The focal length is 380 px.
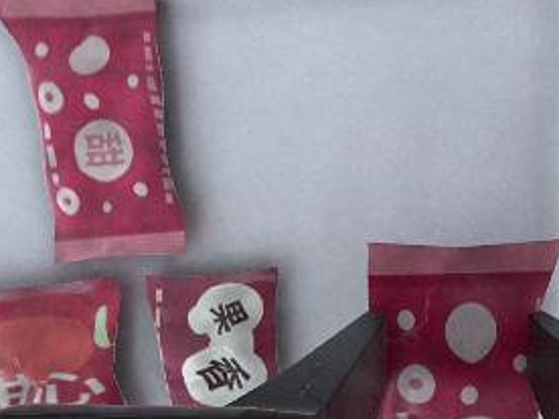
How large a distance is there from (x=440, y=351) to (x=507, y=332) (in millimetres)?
18

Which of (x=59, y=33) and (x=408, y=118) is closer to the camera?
(x=408, y=118)

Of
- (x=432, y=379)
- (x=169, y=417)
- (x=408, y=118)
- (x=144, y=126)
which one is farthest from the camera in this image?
(x=144, y=126)

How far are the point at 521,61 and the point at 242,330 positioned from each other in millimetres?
146

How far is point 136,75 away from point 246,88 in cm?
3.5

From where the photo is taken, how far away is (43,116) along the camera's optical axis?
6.80 inches

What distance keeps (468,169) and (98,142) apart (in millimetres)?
135

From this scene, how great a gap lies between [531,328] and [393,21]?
0.391 feet

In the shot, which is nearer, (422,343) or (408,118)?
(422,343)

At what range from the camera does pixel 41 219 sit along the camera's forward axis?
192 millimetres

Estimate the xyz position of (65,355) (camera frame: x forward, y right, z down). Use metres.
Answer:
(0.174, -0.070, 0.056)

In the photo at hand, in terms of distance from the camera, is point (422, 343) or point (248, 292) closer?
point (422, 343)

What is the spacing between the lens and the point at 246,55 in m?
0.160

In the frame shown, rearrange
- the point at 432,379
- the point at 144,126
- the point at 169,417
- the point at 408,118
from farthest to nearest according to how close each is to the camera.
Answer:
the point at 144,126, the point at 408,118, the point at 432,379, the point at 169,417

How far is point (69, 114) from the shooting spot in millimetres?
169

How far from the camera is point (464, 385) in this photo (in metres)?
0.081

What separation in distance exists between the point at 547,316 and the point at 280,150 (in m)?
0.113

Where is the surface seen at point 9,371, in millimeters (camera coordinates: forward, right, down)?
(180, -89, 61)

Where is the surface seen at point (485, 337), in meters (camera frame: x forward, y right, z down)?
(0.081, 0.052, 0.032)

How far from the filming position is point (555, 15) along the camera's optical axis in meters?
0.116

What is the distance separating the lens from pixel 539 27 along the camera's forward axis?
119mm

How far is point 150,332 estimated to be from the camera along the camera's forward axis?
0.179 metres

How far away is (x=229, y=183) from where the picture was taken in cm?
16.4
